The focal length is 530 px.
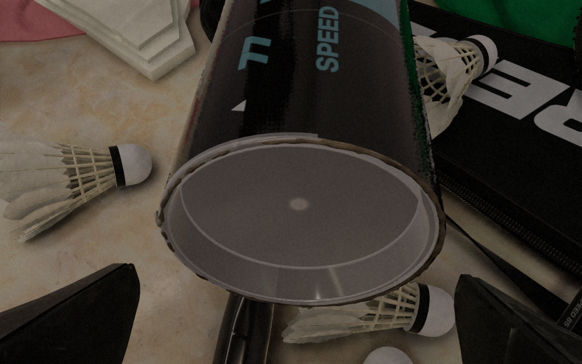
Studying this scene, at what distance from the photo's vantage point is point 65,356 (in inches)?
4.22

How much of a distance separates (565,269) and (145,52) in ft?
1.036

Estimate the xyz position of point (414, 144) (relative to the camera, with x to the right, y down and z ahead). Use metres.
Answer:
(0.027, -0.008, 0.114)

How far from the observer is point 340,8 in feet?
0.447

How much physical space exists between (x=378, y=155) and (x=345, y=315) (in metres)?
0.167

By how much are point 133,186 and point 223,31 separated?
0.730 feet

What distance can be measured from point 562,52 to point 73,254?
35.0 cm

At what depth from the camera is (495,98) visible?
0.348m

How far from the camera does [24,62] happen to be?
41.5cm

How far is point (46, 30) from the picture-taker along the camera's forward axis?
43.2 centimetres

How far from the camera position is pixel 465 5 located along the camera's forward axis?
0.422m

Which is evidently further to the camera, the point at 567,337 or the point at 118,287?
the point at 118,287

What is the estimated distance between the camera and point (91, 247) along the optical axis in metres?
0.324

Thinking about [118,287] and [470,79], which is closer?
[118,287]

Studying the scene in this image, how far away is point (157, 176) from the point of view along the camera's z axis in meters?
0.352

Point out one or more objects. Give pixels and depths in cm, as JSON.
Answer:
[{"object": "white shuttlecock", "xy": [47, 176], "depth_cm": 30.2}, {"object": "black shuttlecock tube", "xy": [303, 71], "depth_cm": 11.6}]

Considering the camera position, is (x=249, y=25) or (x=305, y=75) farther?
(x=249, y=25)

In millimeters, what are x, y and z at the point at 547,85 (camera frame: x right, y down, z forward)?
(170, -64, 352)
